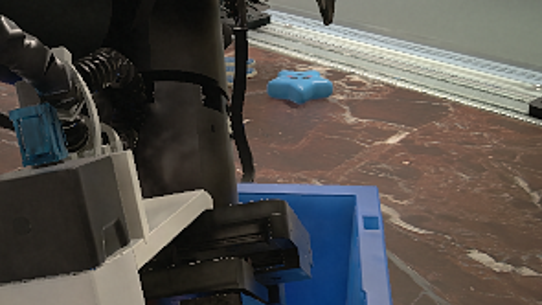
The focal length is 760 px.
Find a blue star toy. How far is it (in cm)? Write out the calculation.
Pixel: (294, 83)
Edge pixels: (266, 87), (332, 87)
Size in pixels = 332 - 266 = 66 px
Actual size ≈ 6.5 cm
Distance from the camera = focal length * actual size / size in pixels = 760 * 6.5 / 66 = 74.8 cm
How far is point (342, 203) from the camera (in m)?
0.330
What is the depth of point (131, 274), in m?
0.200
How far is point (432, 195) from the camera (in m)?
0.574
